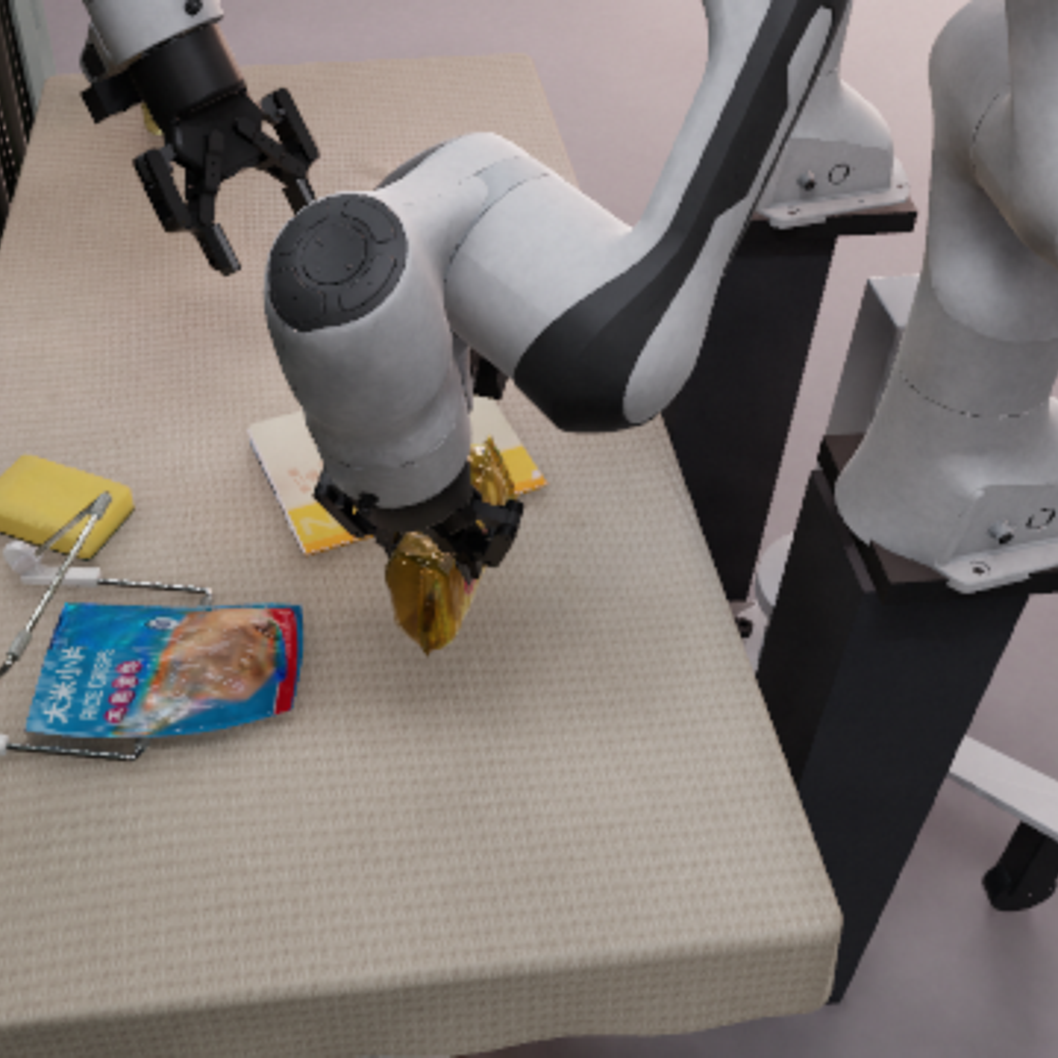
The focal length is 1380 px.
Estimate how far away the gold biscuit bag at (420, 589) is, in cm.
95.0
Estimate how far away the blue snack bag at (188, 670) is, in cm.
97.3
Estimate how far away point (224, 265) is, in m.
1.024
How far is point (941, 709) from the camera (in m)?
1.194
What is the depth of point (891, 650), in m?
1.128
